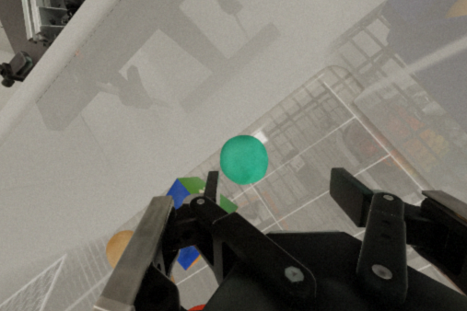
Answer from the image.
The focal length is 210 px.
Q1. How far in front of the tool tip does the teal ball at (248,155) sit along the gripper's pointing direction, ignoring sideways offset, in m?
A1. approx. 0.091 metres

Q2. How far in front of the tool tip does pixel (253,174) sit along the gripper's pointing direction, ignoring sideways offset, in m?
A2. approx. 0.088 metres

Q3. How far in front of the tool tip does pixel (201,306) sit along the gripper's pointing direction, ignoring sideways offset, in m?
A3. approx. 0.052 metres

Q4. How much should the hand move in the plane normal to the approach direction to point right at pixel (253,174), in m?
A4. left 0.002 metres and down 0.042 metres

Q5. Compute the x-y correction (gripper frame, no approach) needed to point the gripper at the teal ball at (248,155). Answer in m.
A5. left 0.010 metres and down 0.019 metres

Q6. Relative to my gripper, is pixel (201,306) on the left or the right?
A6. left

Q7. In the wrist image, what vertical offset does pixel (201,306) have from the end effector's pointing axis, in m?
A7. down 0.212 metres

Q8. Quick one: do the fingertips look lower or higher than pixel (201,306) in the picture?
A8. higher

